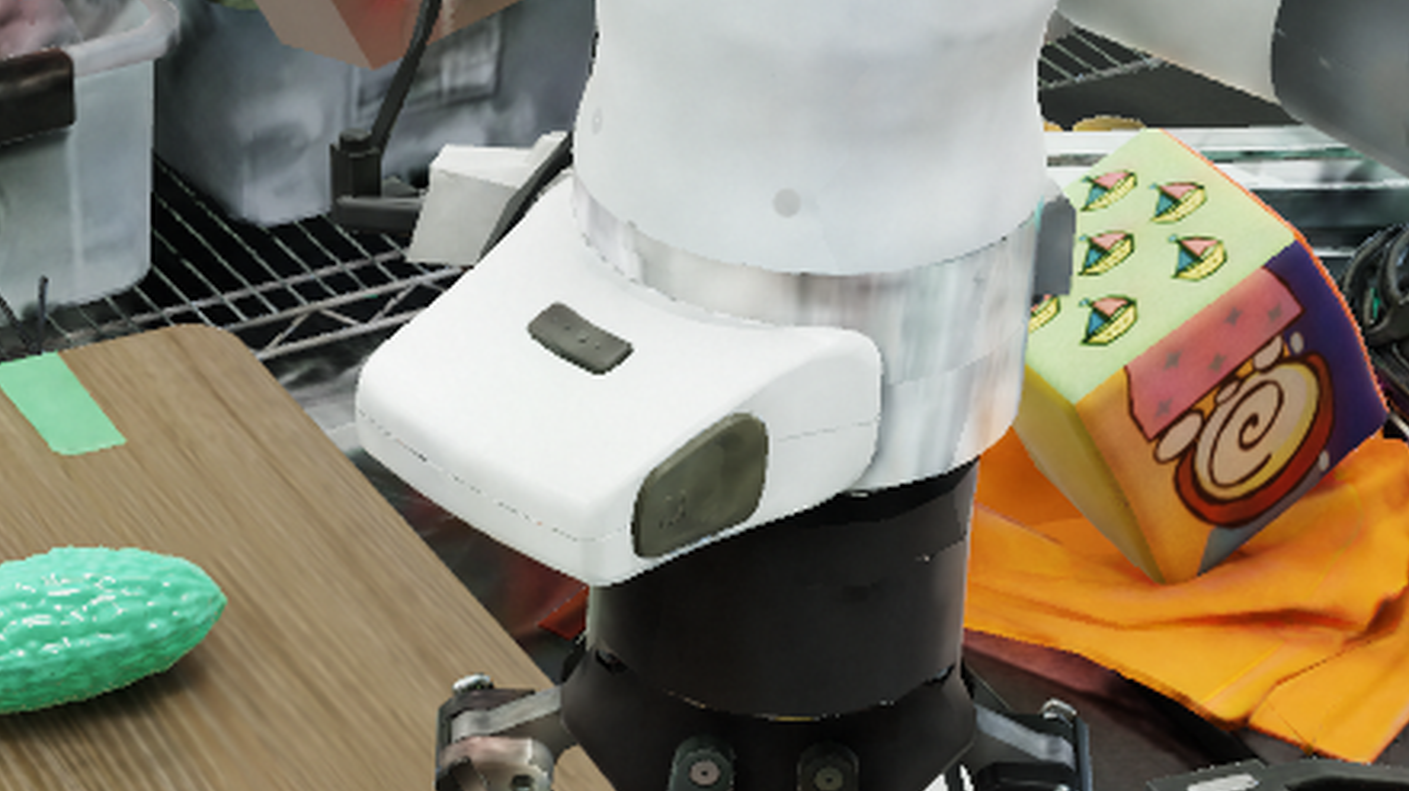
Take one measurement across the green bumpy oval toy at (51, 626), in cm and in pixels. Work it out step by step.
Actual size ≈ 4.1 cm
Opposite edges: (30, 557), (75, 700)
Apparent size = sqrt((75 - 30)^2 + (700 - 557)^2) = 150 px
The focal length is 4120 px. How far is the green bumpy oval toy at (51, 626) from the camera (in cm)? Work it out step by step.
Distance from the camera = focal length * actual size / apparent size = 4120 * 4.1 / 150 = 112.6 cm
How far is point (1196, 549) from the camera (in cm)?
111.6
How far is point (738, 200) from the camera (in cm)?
72.4
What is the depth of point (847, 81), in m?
0.707
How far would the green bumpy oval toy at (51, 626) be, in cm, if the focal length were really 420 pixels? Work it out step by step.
Distance from the camera = focal length * actual size / apparent size = 420 * 4.1 / 150 = 11.5 cm
